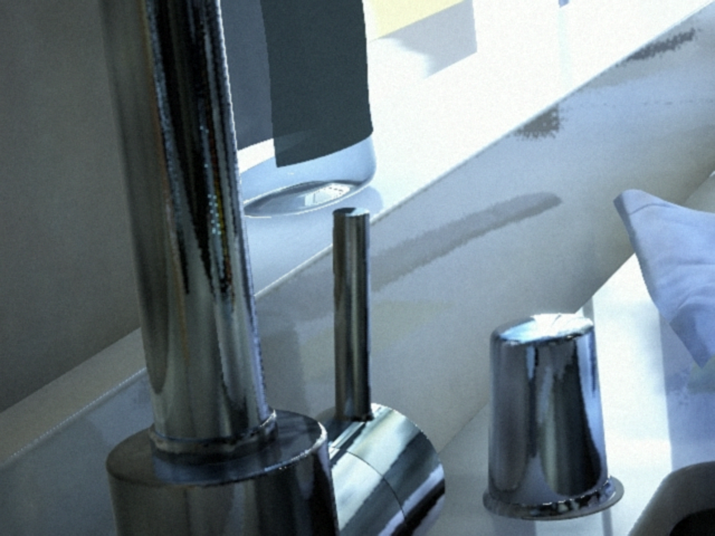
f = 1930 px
The distance from the camera to the faucet spout at (x=153, y=128) is 42.7 cm.
The scene depth at the chrome tapered cylinder at (x=569, y=450) is 67.8 cm.
Measured from the camera, the faucet handle at (x=372, y=434) is 52.9 cm away.
